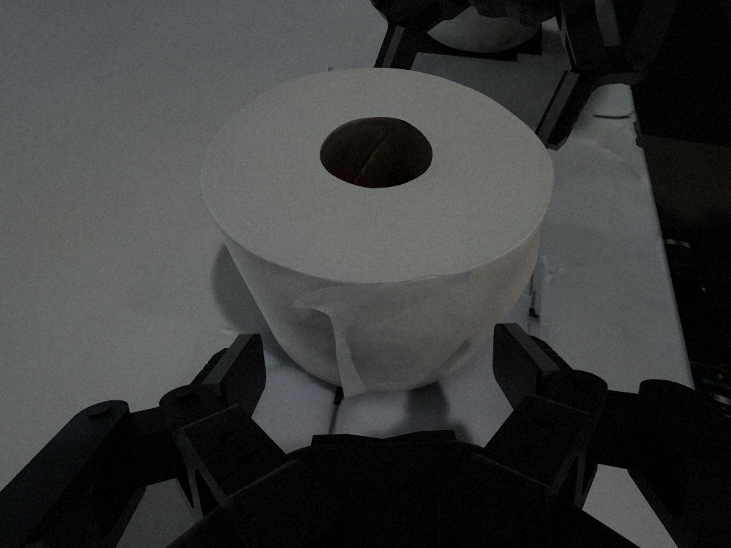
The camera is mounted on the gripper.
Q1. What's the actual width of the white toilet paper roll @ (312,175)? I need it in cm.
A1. approximately 12.9 centimeters

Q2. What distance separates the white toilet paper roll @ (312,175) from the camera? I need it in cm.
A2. approximately 15.1 centimeters

